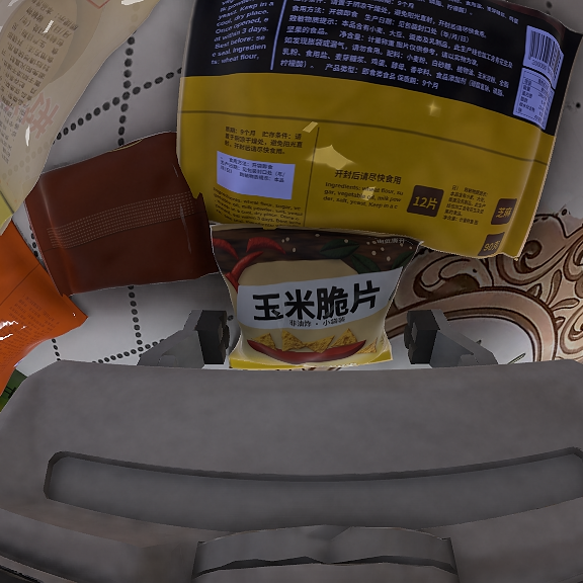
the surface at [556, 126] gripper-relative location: right 106 mm; up 89 mm; forward 19 mm
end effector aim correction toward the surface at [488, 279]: right 90 mm; up 5 mm
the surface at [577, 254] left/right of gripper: right
